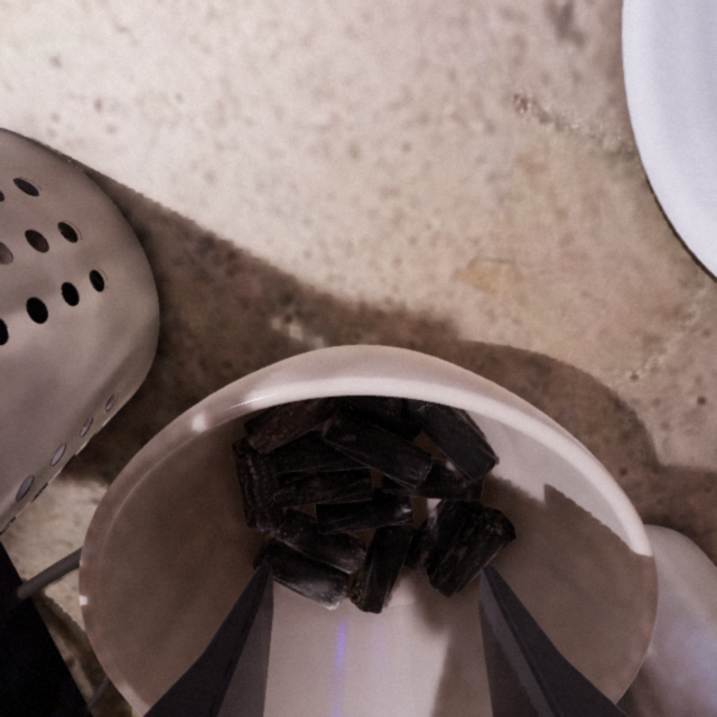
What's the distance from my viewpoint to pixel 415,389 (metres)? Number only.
0.110
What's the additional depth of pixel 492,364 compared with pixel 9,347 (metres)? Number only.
0.085
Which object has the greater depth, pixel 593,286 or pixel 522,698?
pixel 593,286
